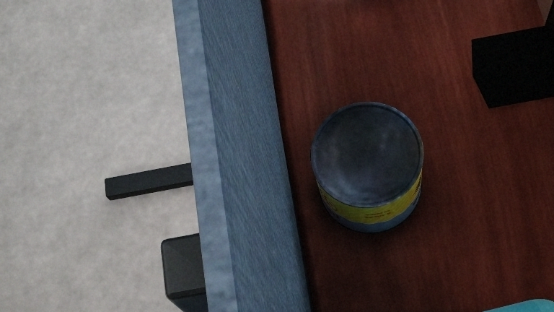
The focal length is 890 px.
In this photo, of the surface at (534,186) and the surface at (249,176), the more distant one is the surface at (534,186).
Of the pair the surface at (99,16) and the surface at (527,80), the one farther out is the surface at (99,16).
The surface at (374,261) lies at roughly 54.5cm from the camera.
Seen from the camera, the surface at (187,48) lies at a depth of 28.1cm.
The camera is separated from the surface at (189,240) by 30.3cm.
